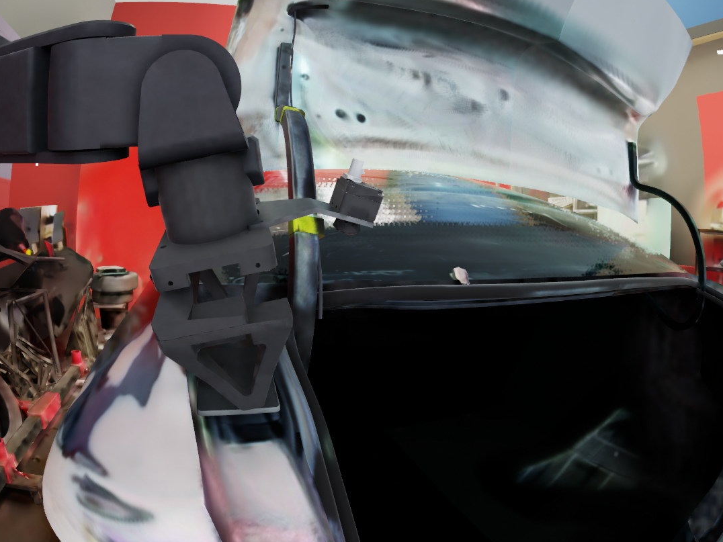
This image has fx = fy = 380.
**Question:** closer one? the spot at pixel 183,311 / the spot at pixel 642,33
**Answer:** The spot at pixel 183,311.

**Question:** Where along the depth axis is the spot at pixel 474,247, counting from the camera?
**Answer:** Around 54.9 cm.

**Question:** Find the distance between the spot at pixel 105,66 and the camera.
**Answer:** Around 13.7 cm.

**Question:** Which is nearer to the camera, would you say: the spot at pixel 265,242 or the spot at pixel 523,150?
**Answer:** The spot at pixel 265,242.

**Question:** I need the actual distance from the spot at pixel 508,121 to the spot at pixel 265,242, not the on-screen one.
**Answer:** Around 77.0 cm.

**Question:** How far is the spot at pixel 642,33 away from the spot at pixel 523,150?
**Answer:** Around 44.7 cm.

